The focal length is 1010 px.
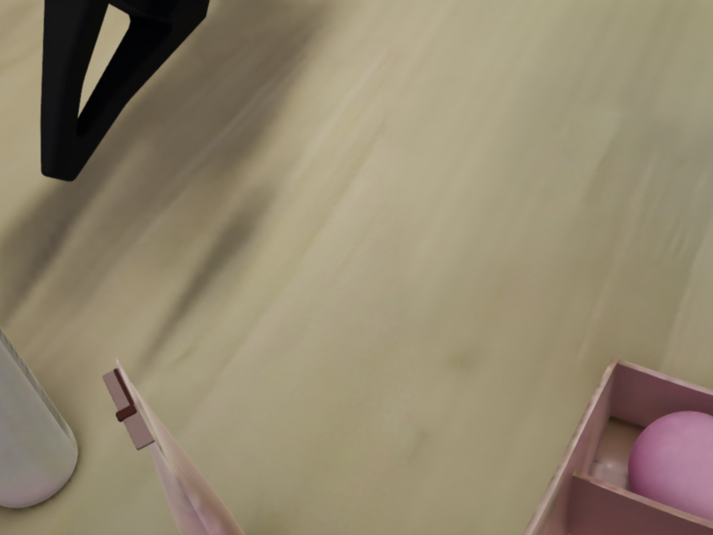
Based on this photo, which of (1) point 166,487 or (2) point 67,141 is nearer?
(1) point 166,487

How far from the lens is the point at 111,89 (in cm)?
33.5

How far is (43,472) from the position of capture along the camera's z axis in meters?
0.383

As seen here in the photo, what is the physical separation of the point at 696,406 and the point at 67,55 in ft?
0.789

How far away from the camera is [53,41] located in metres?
0.306

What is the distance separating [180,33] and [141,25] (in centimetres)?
1.3

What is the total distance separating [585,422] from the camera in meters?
0.319

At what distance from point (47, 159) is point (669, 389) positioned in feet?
0.735

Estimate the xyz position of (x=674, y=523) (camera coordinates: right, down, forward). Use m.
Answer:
(0.100, 0.081, 0.314)

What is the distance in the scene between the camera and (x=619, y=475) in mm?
368

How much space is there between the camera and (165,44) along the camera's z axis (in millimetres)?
341

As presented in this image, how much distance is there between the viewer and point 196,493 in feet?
0.871

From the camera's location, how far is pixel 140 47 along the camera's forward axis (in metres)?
0.340

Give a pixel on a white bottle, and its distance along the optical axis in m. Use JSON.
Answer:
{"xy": [26, 449], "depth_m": 0.370}

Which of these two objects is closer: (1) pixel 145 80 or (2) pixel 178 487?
(2) pixel 178 487

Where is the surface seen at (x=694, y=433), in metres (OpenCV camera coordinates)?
(0.112, 0.055, 0.331)

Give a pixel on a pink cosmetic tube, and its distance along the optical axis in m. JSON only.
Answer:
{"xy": [186, 505], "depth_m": 0.264}

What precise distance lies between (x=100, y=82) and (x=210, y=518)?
0.493ft

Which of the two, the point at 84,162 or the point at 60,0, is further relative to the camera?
the point at 84,162
